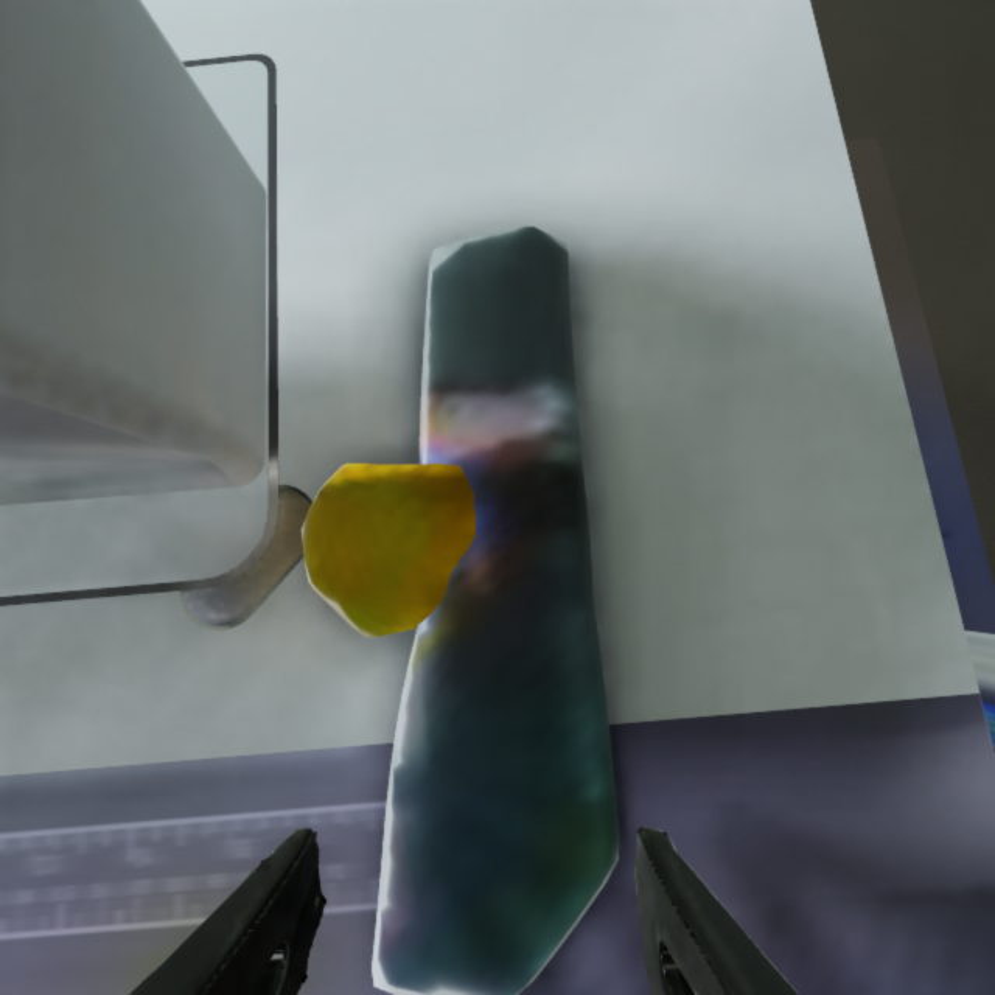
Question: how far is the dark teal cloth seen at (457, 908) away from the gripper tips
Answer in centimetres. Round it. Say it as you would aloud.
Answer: three centimetres

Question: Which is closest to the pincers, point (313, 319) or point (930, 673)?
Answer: point (930, 673)

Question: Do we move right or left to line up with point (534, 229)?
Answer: right

